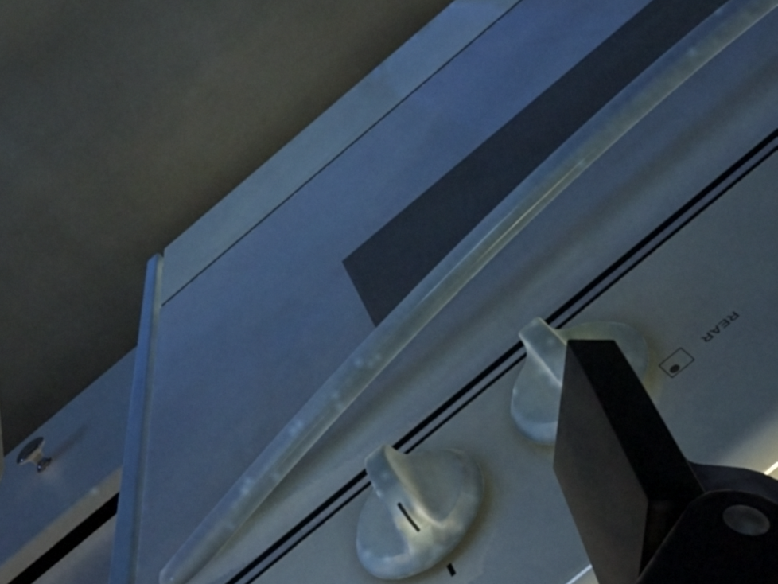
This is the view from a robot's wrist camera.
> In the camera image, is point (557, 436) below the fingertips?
yes
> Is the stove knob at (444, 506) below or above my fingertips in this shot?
below
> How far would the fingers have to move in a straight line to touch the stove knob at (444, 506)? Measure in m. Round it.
approx. 0.25 m
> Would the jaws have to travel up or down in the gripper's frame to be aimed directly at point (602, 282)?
down
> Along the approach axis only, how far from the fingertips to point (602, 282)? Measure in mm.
approx. 280 mm
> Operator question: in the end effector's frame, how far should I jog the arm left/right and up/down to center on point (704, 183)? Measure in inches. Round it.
7 in to the right, 3 in down
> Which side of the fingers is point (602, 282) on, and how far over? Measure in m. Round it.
0.14 m to the right
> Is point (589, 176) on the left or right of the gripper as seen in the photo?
right
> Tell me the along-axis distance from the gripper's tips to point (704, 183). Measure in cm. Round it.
approx. 30 cm
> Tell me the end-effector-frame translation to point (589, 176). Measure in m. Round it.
0.16 m to the right, 0.11 m down, 0.39 m forward
